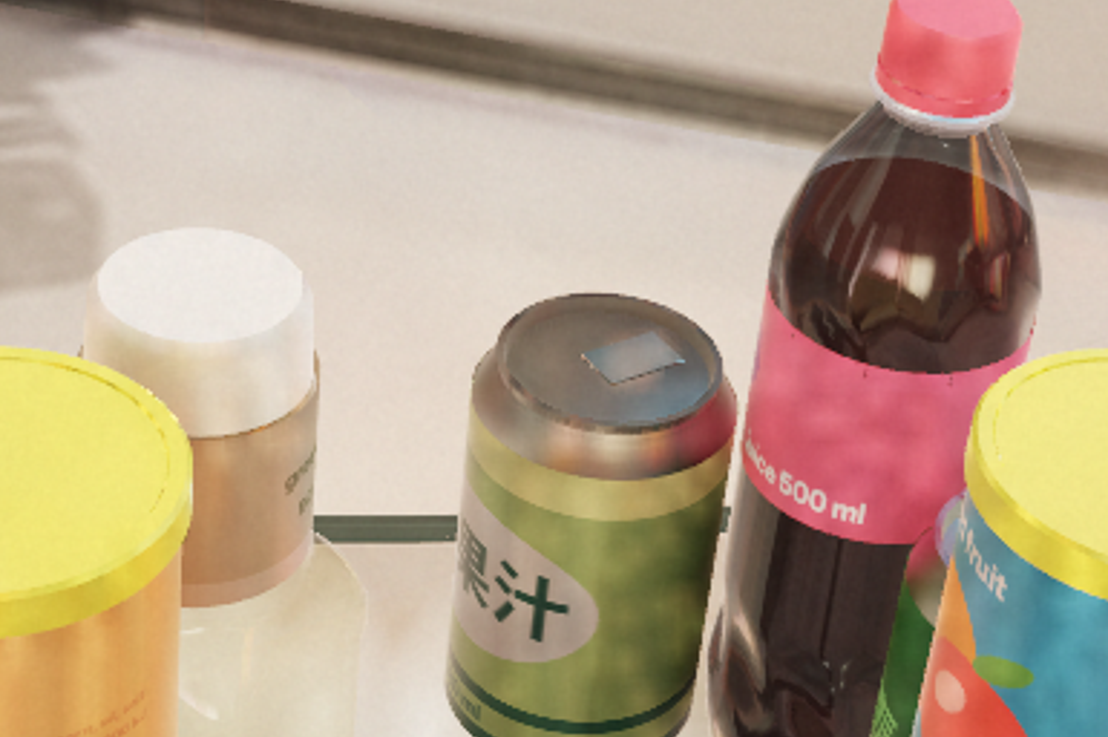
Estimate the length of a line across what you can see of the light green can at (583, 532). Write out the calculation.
Actual size ≈ 6.6 cm
Opposite edges: (457, 512), (716, 553)
Size in pixels = √((716 - 457)² + (553 - 512)²) = 262 px
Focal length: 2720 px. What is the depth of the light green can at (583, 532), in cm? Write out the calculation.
Distance = focal length · actual size / size in pixels = 2720 · 6.6 / 262 = 68.5 cm
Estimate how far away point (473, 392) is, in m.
0.668
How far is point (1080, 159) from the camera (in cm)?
175.5
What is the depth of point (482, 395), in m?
0.664
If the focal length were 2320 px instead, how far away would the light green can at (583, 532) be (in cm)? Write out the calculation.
Distance = focal length · actual size / size in pixels = 2320 · 6.6 / 262 = 58.4 cm
